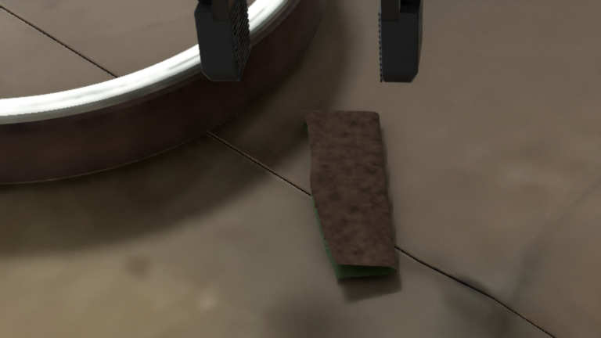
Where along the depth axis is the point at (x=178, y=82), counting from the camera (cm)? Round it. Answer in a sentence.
The camera's distance to the point at (x=178, y=82) comes out to 36 centimeters.

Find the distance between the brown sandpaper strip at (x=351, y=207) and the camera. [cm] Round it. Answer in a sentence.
Seen from the camera, the brown sandpaper strip at (x=351, y=207) lies at a depth of 34 centimeters.

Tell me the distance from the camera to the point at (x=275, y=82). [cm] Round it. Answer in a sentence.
Measured from the camera, the point at (x=275, y=82) is 38 centimeters away.

